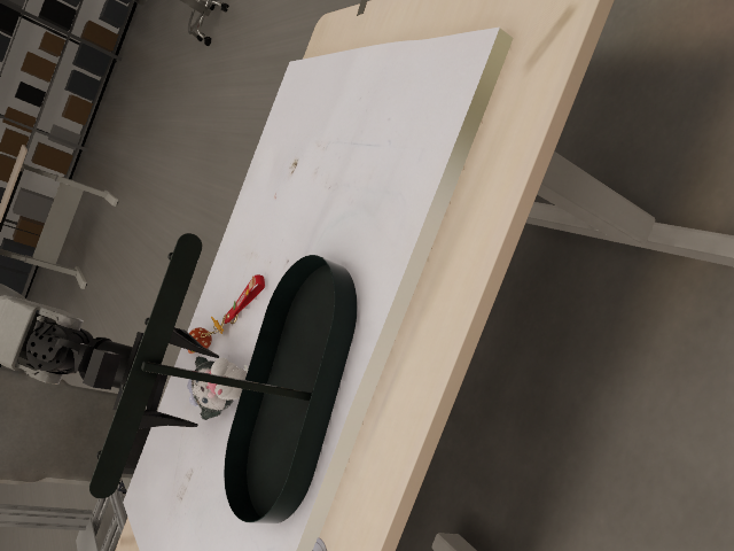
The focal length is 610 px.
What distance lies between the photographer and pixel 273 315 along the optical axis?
29.42 inches

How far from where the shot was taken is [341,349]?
625 millimetres

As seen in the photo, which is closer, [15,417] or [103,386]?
[103,386]

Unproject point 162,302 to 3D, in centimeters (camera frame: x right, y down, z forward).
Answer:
(-18.5, 2.4, 54.9)

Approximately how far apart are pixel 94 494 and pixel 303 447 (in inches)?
7.52

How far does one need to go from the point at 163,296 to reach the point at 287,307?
0.734ft

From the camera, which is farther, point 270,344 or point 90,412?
point 90,412

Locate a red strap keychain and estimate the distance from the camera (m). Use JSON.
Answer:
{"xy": [247, 295], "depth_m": 0.841}

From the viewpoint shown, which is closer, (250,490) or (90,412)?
(250,490)

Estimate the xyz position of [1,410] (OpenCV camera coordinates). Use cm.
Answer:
(-63.2, 23.3, 105.3)

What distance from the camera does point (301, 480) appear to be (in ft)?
2.00

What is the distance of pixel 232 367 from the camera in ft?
2.49

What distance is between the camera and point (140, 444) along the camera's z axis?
3.930ft

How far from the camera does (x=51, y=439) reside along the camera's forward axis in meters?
1.09

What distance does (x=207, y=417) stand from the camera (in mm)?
826

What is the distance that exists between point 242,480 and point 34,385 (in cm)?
59.4

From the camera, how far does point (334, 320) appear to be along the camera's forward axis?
0.62 metres

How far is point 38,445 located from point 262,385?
0.71 m

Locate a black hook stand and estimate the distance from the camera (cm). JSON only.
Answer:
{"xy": [289, 383], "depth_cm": 70.5}
